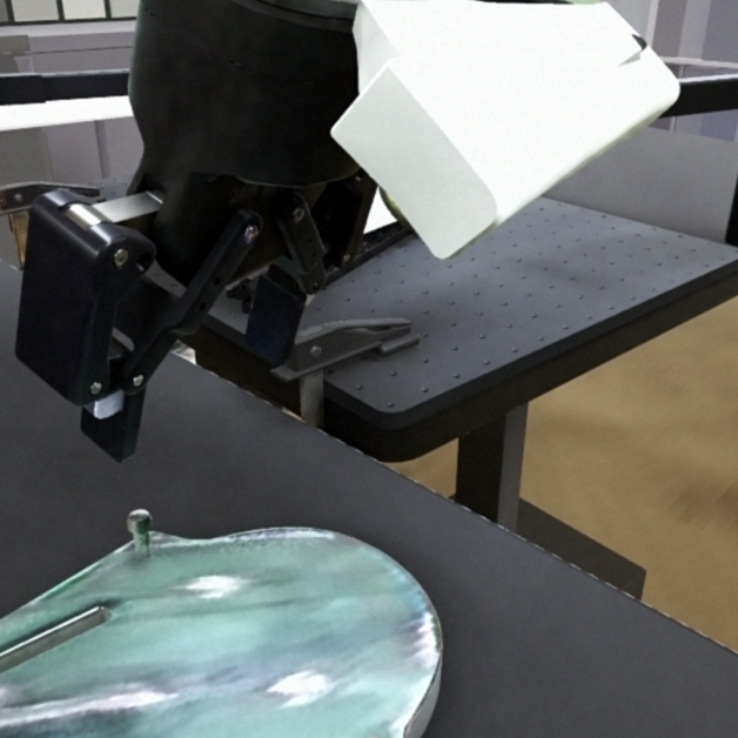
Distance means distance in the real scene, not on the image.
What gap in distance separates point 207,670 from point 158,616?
3.9 cm

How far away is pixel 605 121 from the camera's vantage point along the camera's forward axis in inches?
7.96

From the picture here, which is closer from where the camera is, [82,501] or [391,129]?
[391,129]

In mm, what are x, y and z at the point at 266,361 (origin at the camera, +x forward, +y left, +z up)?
(594, 75, 6)

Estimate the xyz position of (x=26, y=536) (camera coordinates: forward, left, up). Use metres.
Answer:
(0.426, 0.178, -0.087)

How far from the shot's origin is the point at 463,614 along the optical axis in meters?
0.377

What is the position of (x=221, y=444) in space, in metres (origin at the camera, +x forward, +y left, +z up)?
(0.506, 0.091, -0.047)

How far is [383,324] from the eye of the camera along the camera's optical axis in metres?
0.564

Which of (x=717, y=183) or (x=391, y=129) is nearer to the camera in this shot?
(x=391, y=129)

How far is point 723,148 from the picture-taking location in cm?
124.2

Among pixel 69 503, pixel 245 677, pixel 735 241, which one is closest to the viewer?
pixel 245 677

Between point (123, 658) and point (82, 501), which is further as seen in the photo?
point (82, 501)

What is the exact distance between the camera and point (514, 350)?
0.587 meters

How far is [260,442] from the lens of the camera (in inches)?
20.04

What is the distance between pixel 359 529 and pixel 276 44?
0.932 ft

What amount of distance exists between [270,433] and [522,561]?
18.5 centimetres

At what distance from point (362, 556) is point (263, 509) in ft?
0.283

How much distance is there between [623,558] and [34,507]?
1.153 meters

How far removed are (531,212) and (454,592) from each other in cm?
59.1

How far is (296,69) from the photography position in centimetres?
20.7

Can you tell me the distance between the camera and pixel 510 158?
16.4 centimetres

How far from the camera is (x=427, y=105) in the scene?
155mm

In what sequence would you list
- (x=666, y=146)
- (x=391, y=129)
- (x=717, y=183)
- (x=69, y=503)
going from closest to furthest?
(x=391, y=129), (x=69, y=503), (x=717, y=183), (x=666, y=146)
